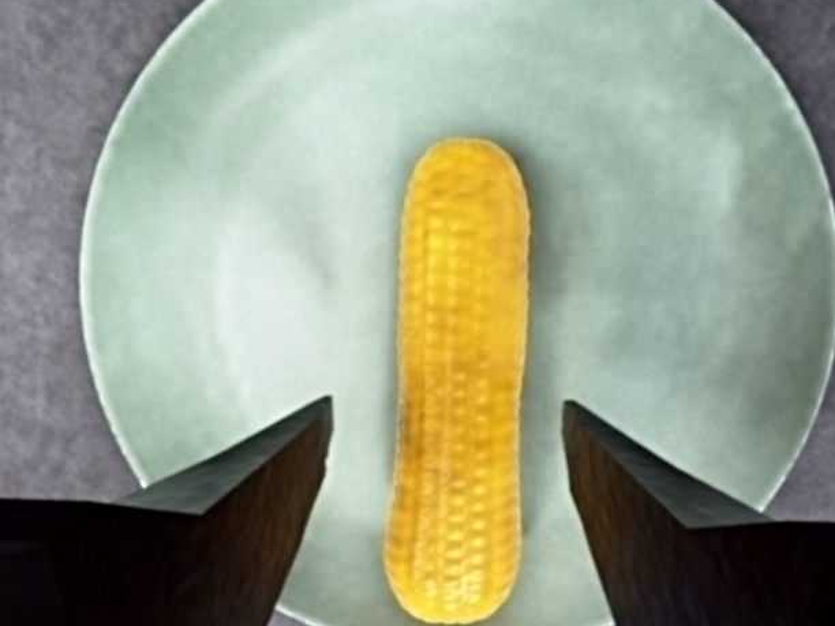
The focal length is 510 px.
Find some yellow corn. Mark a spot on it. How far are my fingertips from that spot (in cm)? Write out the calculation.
Where the fingertips would meet: pixel (449, 425), depth ≈ 13.3 cm
Yellow corn: pixel (465, 259), depth ≈ 12.2 cm
Forward = object depth − fingertip depth = 12.2 − 13.3 = -1.1 cm
Right of the fingertips ≈ 0.4 cm
Down from the fingertips ≈ -4.2 cm
Distance = √(forward² + right² + down²) = √((-1.1)² + 0.4² + (-4.2)²) = 4.4 cm
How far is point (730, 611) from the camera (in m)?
0.067
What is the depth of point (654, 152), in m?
0.147
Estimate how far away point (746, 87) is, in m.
0.129
